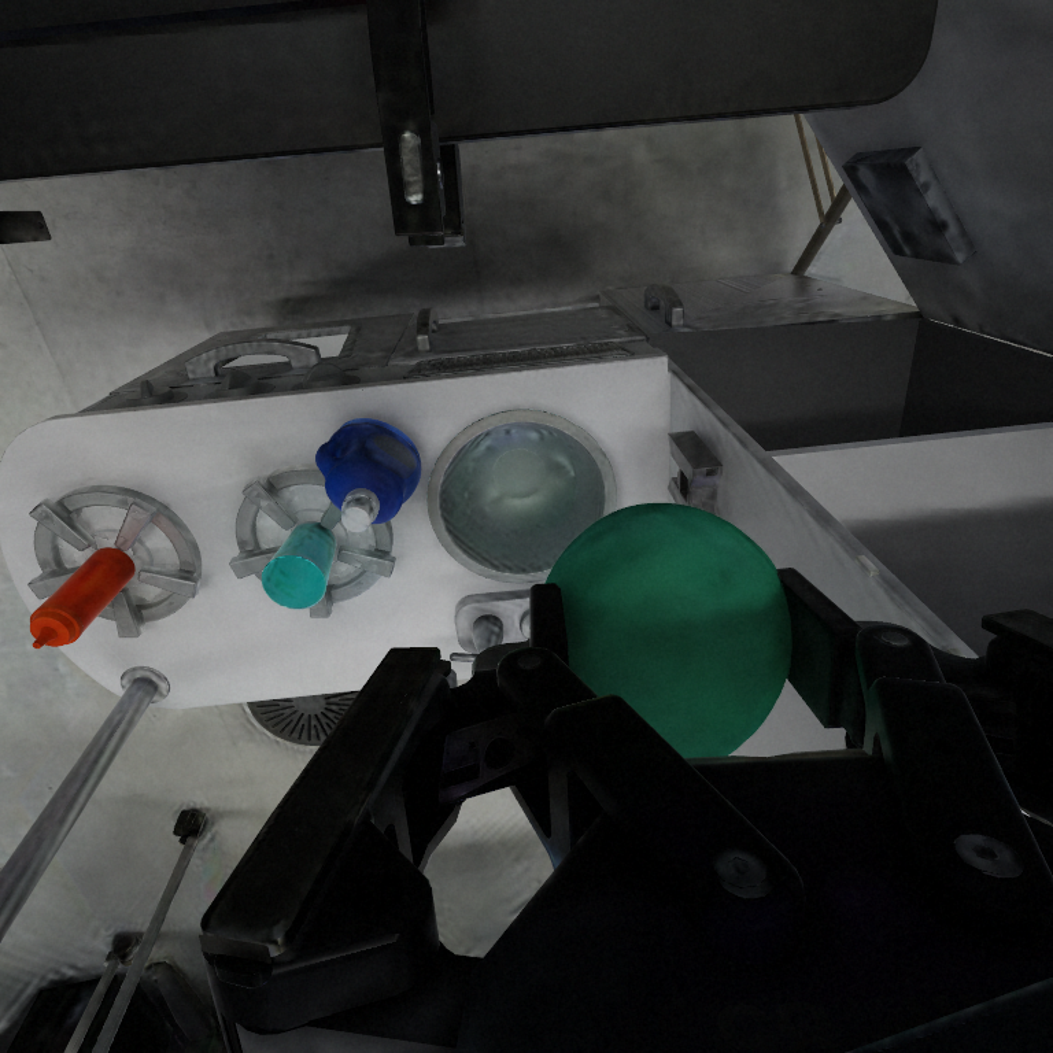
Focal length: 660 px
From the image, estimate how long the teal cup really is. Roughly 7.7 cm.
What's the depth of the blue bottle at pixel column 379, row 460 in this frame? Roughly 47.1 cm.
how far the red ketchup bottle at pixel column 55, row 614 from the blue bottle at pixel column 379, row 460 Roughly 26.4 cm.
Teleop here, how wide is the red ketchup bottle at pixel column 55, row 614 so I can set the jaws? Roughly 3.5 cm.
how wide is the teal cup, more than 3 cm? Yes.
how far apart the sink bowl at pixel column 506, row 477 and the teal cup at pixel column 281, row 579 Roughly 22.2 cm.
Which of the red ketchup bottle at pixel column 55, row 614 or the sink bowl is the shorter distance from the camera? The red ketchup bottle.
